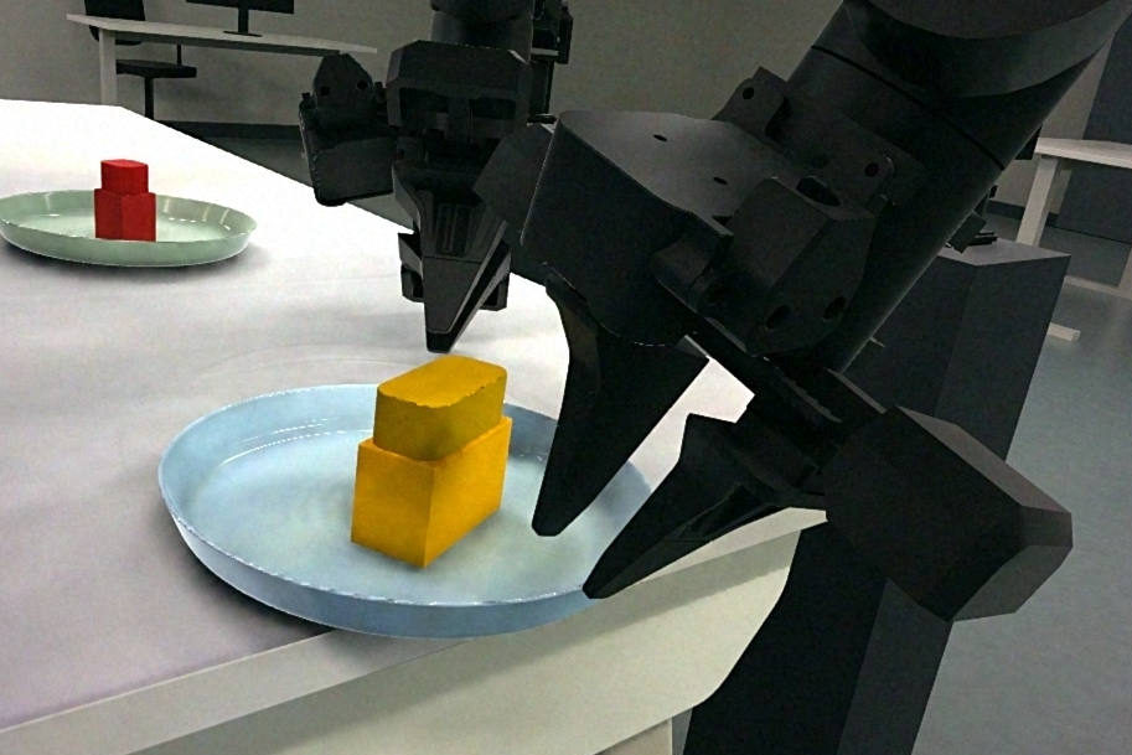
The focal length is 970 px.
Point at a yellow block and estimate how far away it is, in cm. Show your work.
Location: (459, 438)
Opposite edges: (416, 566), (446, 356)
Span in pixels = sqrt((446 - 416)**2 + (566 - 356)**2) = 212 px
Real span ~ 8.0 cm
Distance = focal length * real span / span in pixels = 970 * 8.0 / 212 = 36.6 cm
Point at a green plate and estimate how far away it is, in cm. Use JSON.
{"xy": [24, 215], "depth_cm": 72.7}
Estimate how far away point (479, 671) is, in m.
0.407
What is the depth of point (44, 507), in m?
0.355
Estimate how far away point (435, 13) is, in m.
0.531
